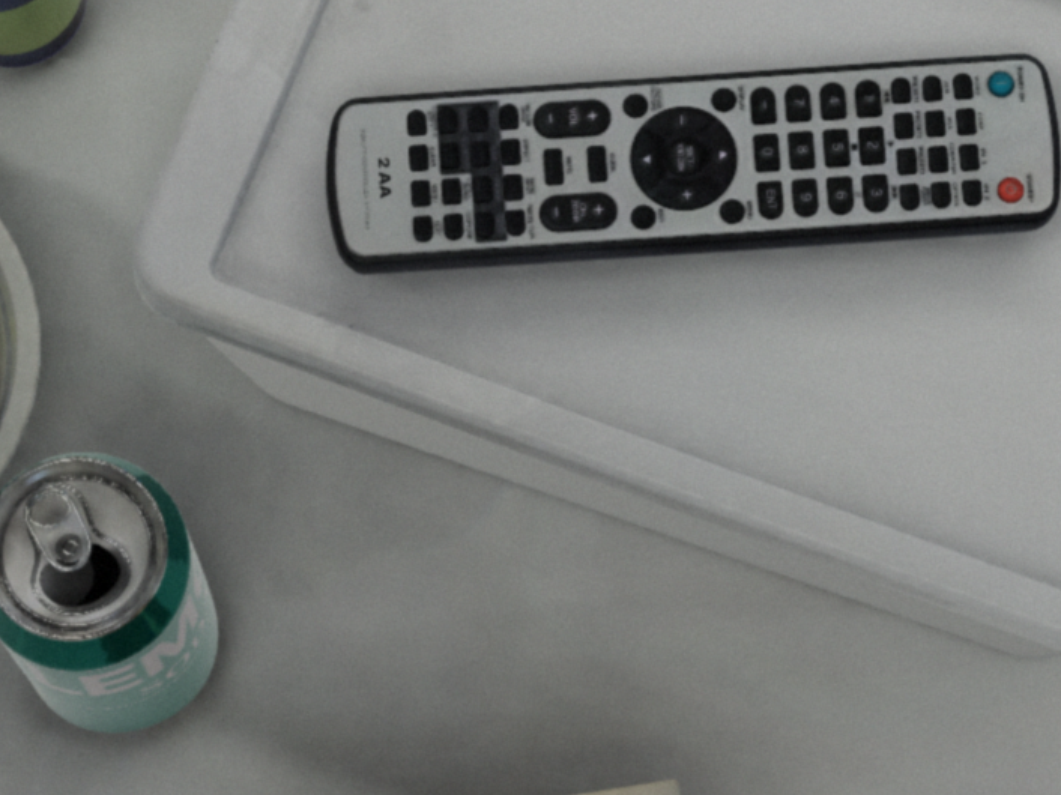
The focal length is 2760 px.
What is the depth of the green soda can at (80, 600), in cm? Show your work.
Real size ≈ 6.2 cm
Edges: (0, 641), (193, 545)
Size in pixels = √((193 - 0)² + (641 - 545)²) = 216 px
Depth = focal length · real size / size in pixels = 2760 · 6.2 / 216 = 79.2 cm
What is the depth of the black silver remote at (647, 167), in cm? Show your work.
Real size ≈ 20.7 cm
Edges: (326, 189), (1059, 140)
Size in pixels = √((1059 - 326)² + (189 - 140)²) = 735 px
Depth = focal length · real size / size in pixels = 2760 · 20.7 / 735 = 77.7 cm
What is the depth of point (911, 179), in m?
0.777
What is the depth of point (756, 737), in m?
0.892
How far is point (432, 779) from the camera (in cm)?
89.5
